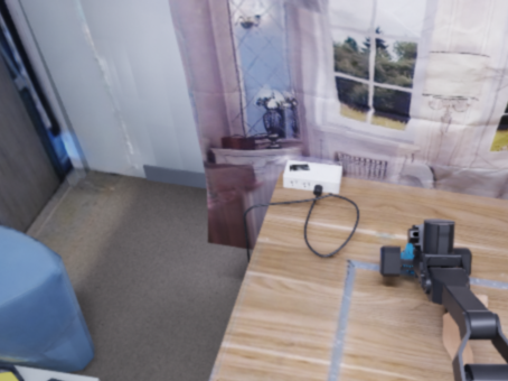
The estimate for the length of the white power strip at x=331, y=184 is 0.14 m.
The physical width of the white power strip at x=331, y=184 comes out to 0.07 m.
